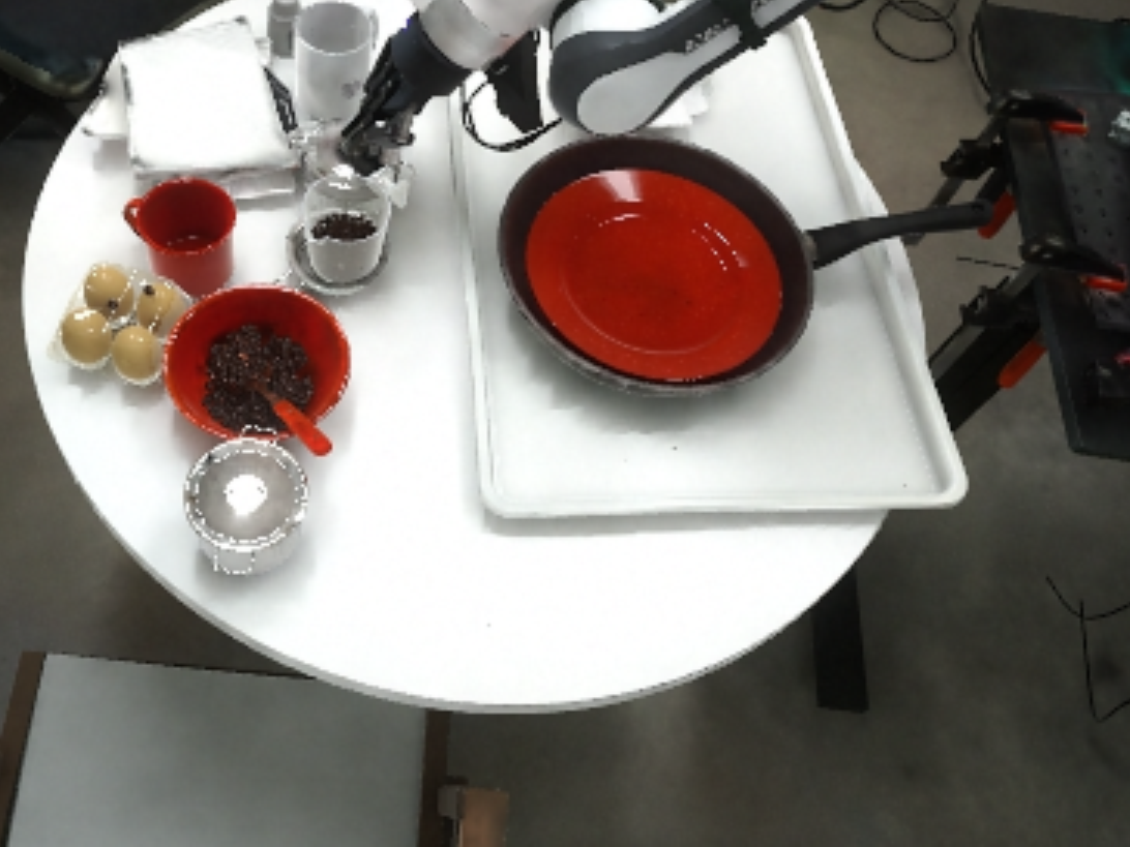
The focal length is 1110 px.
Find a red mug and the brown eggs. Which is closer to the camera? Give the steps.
Red mug: at (187, 237), depth ~ 110.1 cm
Brown eggs: at (97, 327), depth ~ 95.8 cm
Compare the depths: 95.8 < 110.1
Closer: brown eggs
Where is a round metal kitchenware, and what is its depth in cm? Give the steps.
Position in the image: (234, 513)
Endpoints: (183, 494), (306, 494)
Size in the image = 306 - 183 = 123 px
Physical size ~ 9.8 cm
Distance = focal length * physical size / size in the image = 1110 * 9.8 / 123 = 88.4 cm
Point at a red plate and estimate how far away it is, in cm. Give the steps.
Position in the image: (700, 268)
Endpoints: (528, 276), (778, 276)
Size in the image = 778 - 528 = 250 px
Physical size ~ 25.4 cm
Distance = focal length * physical size / size in the image = 1110 * 25.4 / 250 = 112.8 cm
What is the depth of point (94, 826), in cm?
111.2
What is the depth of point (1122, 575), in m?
1.80
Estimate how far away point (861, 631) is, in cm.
170.8
